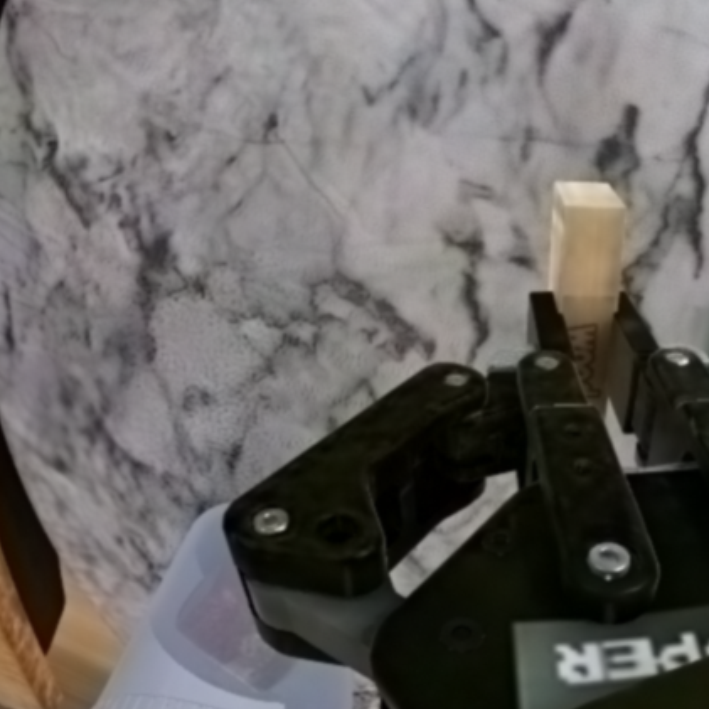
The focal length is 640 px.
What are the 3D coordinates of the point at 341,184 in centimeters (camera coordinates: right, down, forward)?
(-0.6, -6.0, 22.5)

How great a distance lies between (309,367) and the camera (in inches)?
10.33

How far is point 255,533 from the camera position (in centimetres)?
8.7

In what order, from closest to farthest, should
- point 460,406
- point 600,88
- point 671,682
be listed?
1. point 671,682
2. point 460,406
3. point 600,88

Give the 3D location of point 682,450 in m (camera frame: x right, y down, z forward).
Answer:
(0.054, 0.017, 0.097)

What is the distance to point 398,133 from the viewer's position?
0.213m

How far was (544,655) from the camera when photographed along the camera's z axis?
0.066 metres

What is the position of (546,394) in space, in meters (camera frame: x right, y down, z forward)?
(0.034, 0.007, 0.110)

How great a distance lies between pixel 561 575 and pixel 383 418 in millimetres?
44

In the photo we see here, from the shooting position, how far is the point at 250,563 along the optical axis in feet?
0.287

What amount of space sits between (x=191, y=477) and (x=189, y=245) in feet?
0.379

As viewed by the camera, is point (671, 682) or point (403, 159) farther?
point (403, 159)

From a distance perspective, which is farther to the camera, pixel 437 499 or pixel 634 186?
pixel 634 186

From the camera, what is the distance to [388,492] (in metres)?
0.110

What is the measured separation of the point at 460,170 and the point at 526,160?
2.4cm

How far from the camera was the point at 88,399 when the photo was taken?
0.948ft

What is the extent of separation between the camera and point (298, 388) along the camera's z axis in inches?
10.53

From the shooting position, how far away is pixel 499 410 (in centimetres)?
11.9

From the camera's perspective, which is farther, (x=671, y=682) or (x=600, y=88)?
(x=600, y=88)

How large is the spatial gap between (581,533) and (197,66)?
20.5 cm

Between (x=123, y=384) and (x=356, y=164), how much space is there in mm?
146

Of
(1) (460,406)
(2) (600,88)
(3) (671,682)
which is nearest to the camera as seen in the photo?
(3) (671,682)
